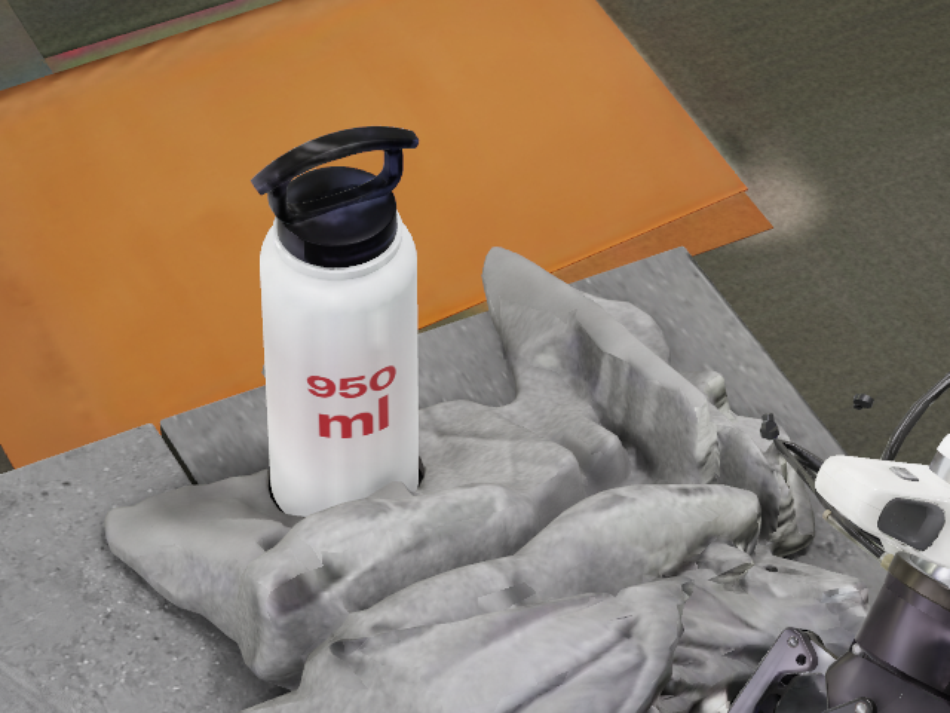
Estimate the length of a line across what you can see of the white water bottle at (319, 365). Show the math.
Physical size ≈ 8.9 cm
Endpoints: (265, 368), (416, 360)
Size in the image = √((416 - 265)² + (368 - 360)²) = 151 px
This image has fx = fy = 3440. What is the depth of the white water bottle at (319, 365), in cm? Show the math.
Depth = focal length × physical size / size in the image = 3440 × 8.9 / 151 = 202.8 cm
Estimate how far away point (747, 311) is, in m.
3.614
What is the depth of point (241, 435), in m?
2.153
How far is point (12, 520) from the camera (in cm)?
210.6
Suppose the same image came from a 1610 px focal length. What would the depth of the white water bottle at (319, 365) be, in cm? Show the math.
Depth = focal length × physical size / size in the image = 1610 × 8.9 / 151 = 94.9 cm
